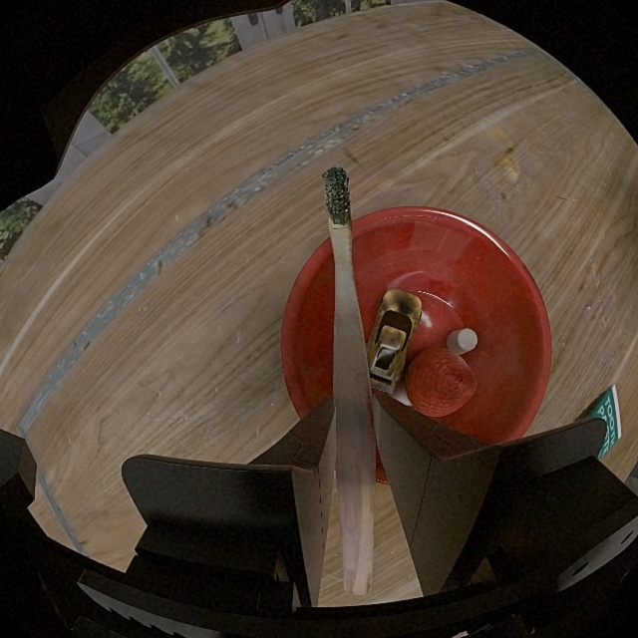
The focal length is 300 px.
Give the 3D distance separating point <458, 166> and the wooden toothbrush at <353, 366>.
Options: 0.057 metres | 0.473 metres | 0.116 metres | 0.234 metres
0.234 metres
What distance separates point <630, 358> from the camera?
Options: 0.357 metres | 0.127 metres | 0.253 metres | 0.179 metres
0.179 metres
Depth to the wooden toothbrush at <353, 366>, please.
Options: 0.109 metres | 0.023 metres | 0.051 metres
0.109 metres
How far is the red fruit at <449, 382> from where the picture was taken?
Options: 0.220 metres | 0.146 metres
0.146 metres
